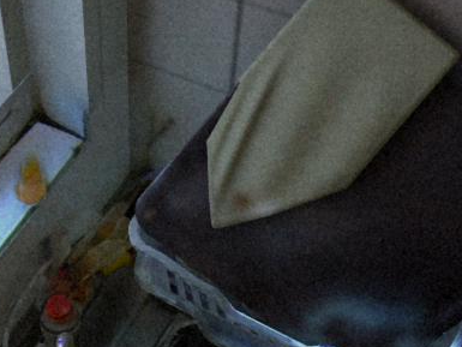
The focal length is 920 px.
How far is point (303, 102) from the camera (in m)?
0.97
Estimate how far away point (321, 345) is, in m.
1.13
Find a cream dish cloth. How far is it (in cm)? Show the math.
Position in the image: (381, 51)
Opposite edges: (212, 226), (401, 7)
Span in pixels = √((401 - 212)² + (226 - 7)²) = 289 px
True span ≈ 31.5 cm
Depth = focal length × true span / span in pixels = 920 × 31.5 / 289 = 100.3 cm
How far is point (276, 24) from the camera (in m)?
1.03
